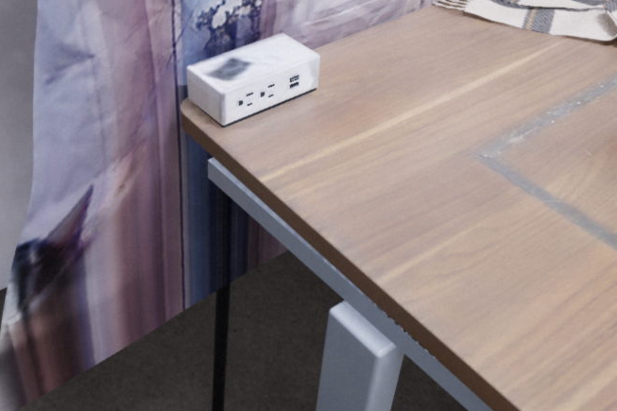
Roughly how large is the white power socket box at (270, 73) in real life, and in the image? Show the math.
Physical size ≈ 15.5 cm
Edges: (191, 101), (320, 56)
Size in the image = √((320 - 191)² + (101 - 56)²) = 137 px
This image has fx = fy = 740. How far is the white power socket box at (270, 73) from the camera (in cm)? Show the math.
Distance from the camera = focal length × physical size / size in the image = 740 × 15.5 / 137 = 83.7 cm
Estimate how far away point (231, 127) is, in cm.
82.0
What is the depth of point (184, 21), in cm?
81.8
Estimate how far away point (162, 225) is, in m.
0.967
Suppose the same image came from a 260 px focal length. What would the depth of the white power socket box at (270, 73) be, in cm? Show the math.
Distance from the camera = focal length × physical size / size in the image = 260 × 15.5 / 137 = 29.4 cm
